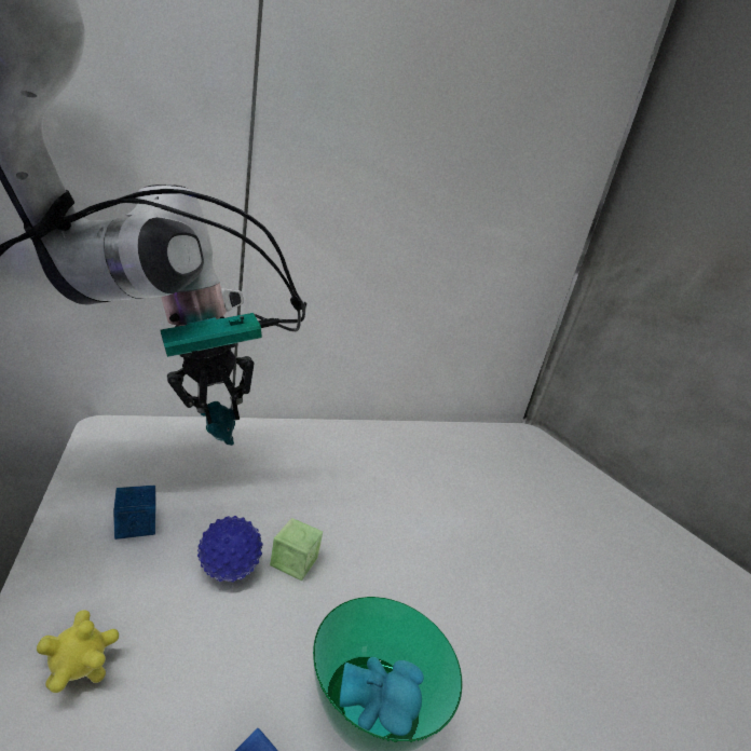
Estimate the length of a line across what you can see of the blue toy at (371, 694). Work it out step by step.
Actual size ≈ 8.5 cm
Edge pixels: (341, 691), (421, 700)
Apparent size = √((421 − 341)² + (700 − 691)²) = 81 px
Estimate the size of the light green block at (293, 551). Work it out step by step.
Actual size ≈ 7.4 cm
Edge pixels: (283, 572), (307, 524)
Apparent size = √((307 − 283)² + (572 − 524)²) = 54 px
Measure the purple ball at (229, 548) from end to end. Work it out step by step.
Actual size ≈ 8.0 cm
Edge pixels: (202, 537), (258, 560)
Apparent size = √((258 − 202)² + (560 − 537)²) = 61 px
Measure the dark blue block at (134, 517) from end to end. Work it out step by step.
Actual size ≈ 7.3 cm
Edge pixels: (134, 486), (134, 537)
Apparent size = 537 − 486 = 51 px
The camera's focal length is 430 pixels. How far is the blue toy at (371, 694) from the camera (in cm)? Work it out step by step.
Depth = focal length × actual size ÷ apparent size = 430 × 8.5 ÷ 81 = 45.1 cm
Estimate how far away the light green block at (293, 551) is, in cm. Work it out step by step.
Depth = focal length × actual size ÷ apparent size = 430 × 7.4 ÷ 54 = 58.9 cm
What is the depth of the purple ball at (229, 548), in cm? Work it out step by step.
Depth = focal length × actual size ÷ apparent size = 430 × 8.0 ÷ 61 = 56.4 cm
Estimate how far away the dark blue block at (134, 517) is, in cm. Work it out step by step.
Depth = focal length × actual size ÷ apparent size = 430 × 7.3 ÷ 51 = 61.5 cm
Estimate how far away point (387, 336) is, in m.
1.040
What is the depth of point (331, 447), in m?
0.969
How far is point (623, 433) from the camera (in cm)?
105.4
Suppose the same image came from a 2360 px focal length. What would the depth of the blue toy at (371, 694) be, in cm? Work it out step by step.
Depth = focal length × actual size ÷ apparent size = 2360 × 8.5 ÷ 81 = 247.7 cm
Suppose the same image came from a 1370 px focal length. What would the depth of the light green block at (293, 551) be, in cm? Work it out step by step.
Depth = focal length × actual size ÷ apparent size = 1370 × 7.4 ÷ 54 = 187.7 cm
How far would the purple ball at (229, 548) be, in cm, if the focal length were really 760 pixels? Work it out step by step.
Depth = focal length × actual size ÷ apparent size = 760 × 8.0 ÷ 61 = 99.7 cm
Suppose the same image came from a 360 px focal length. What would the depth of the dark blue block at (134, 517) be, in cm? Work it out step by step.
Depth = focal length × actual size ÷ apparent size = 360 × 7.3 ÷ 51 = 51.5 cm
